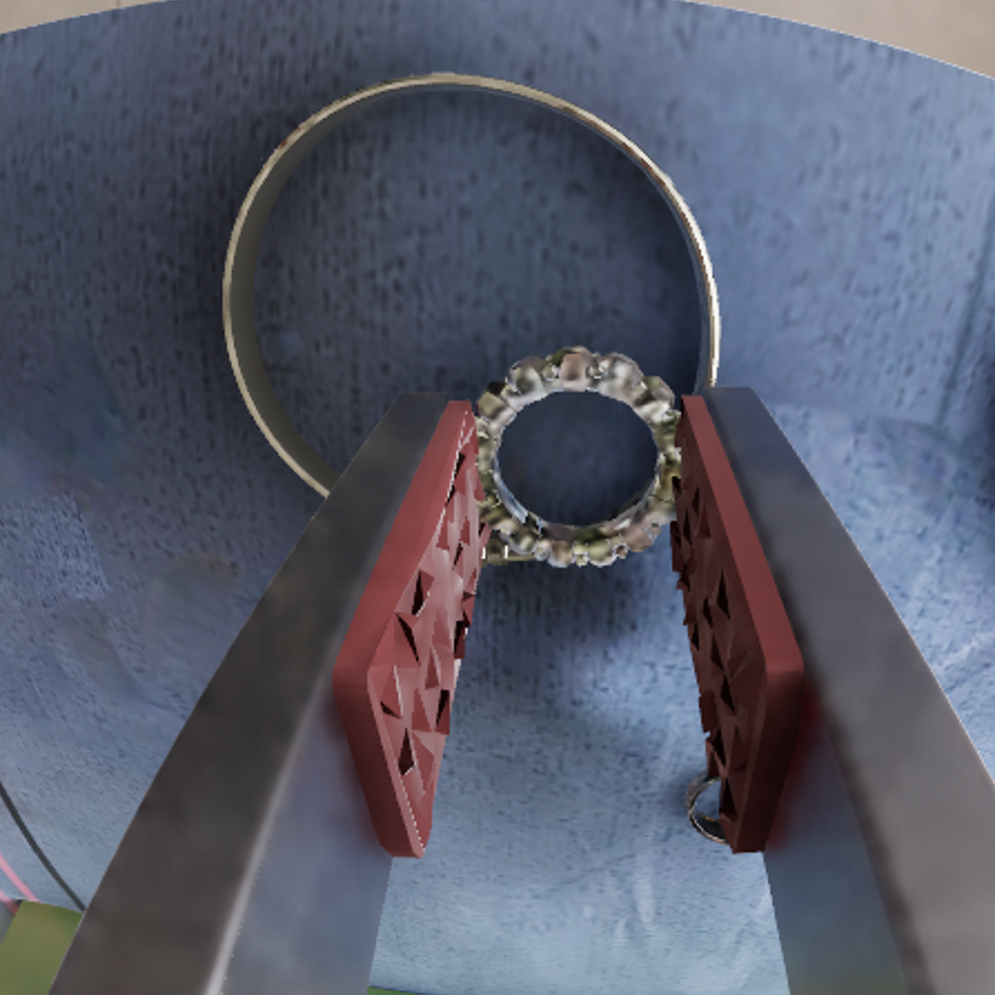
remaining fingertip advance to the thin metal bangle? About 12mm
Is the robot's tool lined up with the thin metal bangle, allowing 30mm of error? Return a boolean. False
